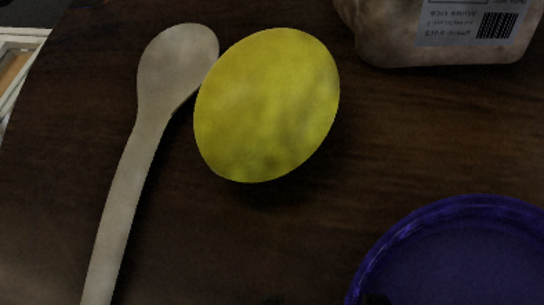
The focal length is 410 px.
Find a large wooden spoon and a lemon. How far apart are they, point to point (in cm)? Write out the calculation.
Large wooden spoon: pixel (177, 62), depth ≈ 18.2 cm
Lemon: pixel (271, 133), depth ≈ 11.7 cm
Gap in the image plane ≈ 6.0 cm
Depth gap = 18.2 - 11.7 = 6.5 cm
Distance = sqrt(gap in the image plane^2 + depth gap^2) = sqrt(6.0^2 + 6.5^2) = 8.8 cm
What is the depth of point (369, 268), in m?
0.117
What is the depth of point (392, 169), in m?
0.151
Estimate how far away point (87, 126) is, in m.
0.163
